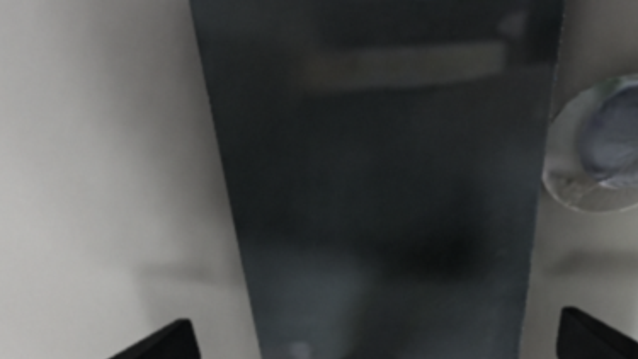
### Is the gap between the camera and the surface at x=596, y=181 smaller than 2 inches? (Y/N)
N

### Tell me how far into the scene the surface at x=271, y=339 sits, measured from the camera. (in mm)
134 millimeters

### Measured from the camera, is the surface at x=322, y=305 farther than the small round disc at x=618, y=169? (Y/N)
Y

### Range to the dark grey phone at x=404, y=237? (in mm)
114 millimeters

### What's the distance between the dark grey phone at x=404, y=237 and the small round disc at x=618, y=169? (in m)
0.051 meters

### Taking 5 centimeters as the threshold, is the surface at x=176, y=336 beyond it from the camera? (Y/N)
Y

